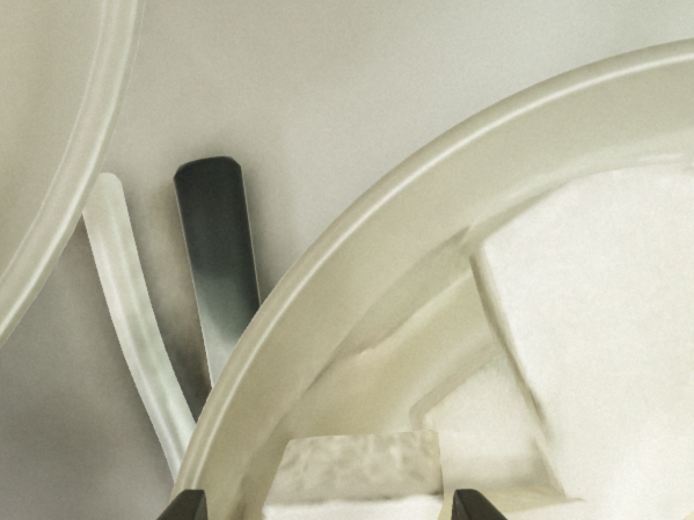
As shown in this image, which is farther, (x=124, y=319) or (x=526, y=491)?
(x=124, y=319)

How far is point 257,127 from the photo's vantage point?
0.193 m

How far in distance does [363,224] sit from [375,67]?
93 mm

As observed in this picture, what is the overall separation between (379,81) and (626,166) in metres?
0.073

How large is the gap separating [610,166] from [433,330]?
46mm

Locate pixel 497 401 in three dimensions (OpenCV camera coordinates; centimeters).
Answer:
(2.6, 2.5, 14.6)

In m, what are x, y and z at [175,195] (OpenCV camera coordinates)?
(-0.040, -0.015, 0.191)

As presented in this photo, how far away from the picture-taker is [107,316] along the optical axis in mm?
188

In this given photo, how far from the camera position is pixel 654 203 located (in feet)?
0.460

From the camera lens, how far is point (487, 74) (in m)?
0.196

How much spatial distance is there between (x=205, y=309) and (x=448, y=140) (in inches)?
3.34

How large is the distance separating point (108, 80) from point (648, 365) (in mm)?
97

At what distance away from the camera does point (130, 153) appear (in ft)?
0.626

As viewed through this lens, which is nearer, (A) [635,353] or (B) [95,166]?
(B) [95,166]

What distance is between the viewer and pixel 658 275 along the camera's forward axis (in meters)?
0.140

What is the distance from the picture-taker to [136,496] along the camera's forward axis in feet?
0.606

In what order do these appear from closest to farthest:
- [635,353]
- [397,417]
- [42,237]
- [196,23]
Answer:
[42,237] → [635,353] → [397,417] → [196,23]

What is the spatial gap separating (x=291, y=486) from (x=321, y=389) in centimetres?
2.1

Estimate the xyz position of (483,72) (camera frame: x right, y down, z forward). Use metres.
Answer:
(0.032, -0.044, 0.196)

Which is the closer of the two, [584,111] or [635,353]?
[584,111]

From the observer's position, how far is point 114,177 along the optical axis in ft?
0.598

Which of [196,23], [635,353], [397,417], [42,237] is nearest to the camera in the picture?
[42,237]

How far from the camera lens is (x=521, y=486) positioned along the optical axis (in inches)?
5.73
